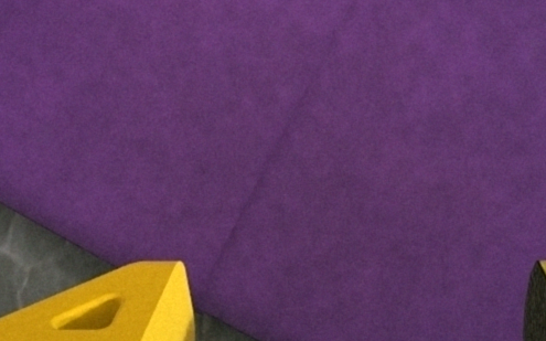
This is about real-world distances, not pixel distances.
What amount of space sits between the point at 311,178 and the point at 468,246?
0.029 metres

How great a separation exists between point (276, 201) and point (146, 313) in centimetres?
7.8

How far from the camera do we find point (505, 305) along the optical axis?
166 millimetres

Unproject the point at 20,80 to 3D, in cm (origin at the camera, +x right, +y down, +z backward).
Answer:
(-4.3, -1.6, -17.3)

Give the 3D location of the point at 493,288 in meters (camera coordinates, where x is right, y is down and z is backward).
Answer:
(0.038, 0.020, -0.165)

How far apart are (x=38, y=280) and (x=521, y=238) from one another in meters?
0.088

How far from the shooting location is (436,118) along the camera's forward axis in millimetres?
162

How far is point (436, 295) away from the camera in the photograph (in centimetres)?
16.7

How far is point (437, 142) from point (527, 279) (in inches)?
1.11

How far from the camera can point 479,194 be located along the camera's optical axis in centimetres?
16.3

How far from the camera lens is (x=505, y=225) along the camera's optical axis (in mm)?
163

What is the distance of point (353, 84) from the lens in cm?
16.3

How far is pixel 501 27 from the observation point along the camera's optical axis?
0.158 metres

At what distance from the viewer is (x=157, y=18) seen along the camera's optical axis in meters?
0.167

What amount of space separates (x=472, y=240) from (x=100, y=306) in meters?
0.085

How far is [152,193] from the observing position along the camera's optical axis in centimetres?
17.3

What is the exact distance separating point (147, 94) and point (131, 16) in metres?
0.013

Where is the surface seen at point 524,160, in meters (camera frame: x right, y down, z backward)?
(0.042, -0.002, -0.161)
